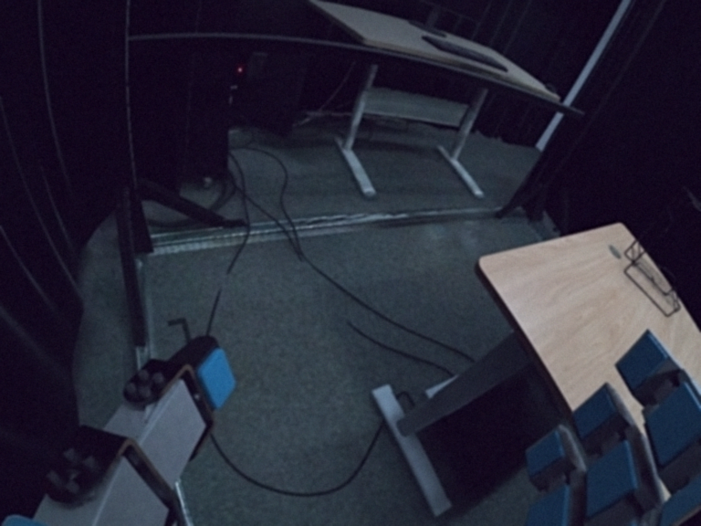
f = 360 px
When you look at this picture and think about how far things are from the camera, which would you say is nearer, the surface at [179, 72] or the surface at [181, 145]? Answer in JSON.
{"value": "surface at [179, 72]"}
What is the direct line distance between the surface at [179, 72] and the surface at [424, 248], in cm? Answer in JSON.
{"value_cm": 119.9}
Please tell me the depth of the surface at [424, 248] as seen from the camera. In cm, please. Answer in JSON.
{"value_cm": 154.3}
Is the camera closer to the surface at [13, 468] than to the surface at [469, 430]? Answer in JSON.
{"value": true}
Report the point-to-point distance between the surface at [361, 184] and the surface at [469, 430]. In cm, please. Answer in JSON.
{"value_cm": 115.0}
